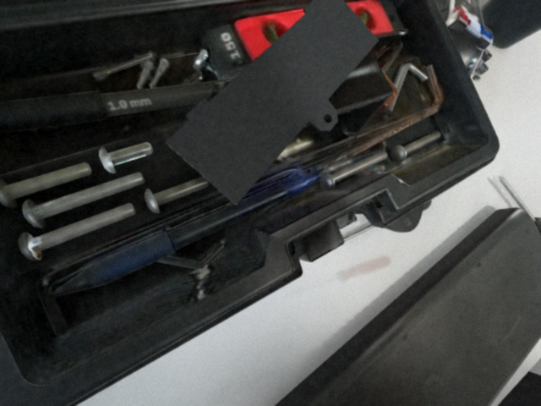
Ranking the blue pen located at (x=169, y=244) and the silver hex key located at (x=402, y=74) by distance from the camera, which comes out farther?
silver hex key
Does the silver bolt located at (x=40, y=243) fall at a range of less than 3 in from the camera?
Nope
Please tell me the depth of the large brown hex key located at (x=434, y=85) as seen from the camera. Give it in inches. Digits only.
8.0
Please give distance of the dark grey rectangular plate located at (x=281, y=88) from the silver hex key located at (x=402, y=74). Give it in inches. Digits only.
5.1
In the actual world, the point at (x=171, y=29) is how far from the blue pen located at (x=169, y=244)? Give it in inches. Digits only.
4.3
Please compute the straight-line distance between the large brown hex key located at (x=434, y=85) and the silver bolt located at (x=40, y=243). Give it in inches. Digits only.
10.0
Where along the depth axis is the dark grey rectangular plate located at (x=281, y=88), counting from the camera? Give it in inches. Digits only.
4.3
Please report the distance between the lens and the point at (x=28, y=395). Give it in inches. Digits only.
3.6
